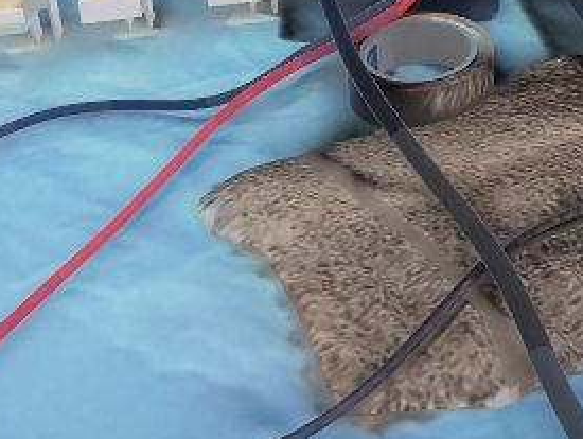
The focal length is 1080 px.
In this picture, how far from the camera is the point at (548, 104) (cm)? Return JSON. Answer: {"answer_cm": 35}
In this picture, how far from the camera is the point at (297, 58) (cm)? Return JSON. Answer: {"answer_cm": 36}
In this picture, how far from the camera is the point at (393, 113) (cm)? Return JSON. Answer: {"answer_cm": 31}
